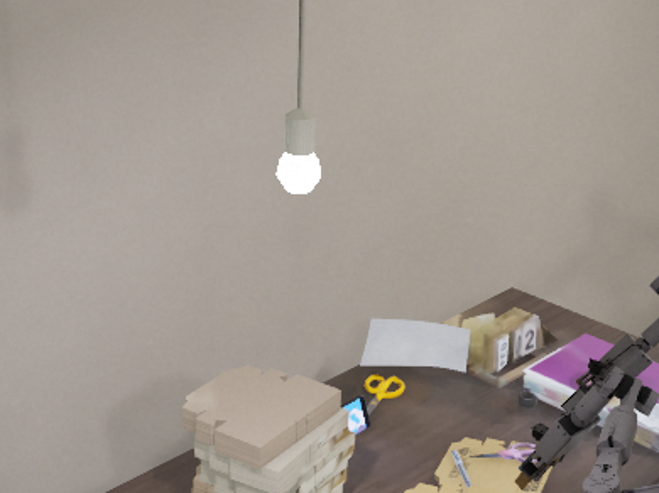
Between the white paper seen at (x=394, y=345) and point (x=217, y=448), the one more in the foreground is point (x=217, y=448).
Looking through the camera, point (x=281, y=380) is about 10.3 feet away.
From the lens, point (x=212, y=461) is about 9.9 feet away.
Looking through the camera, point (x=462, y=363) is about 12.2 feet away.
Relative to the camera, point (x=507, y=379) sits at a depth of 12.2 feet.
